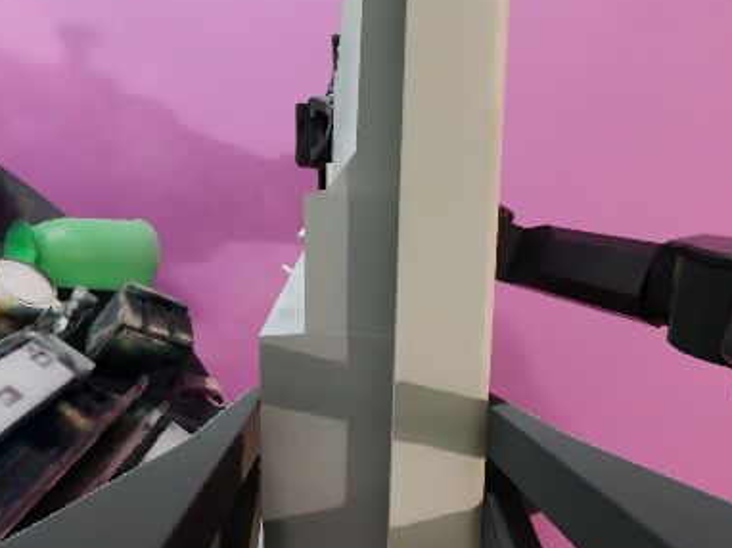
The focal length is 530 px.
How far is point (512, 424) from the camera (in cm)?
8.5
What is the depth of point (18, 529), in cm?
27.8
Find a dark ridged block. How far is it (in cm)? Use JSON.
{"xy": [148, 340], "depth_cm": 47.2}
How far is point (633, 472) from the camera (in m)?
0.07
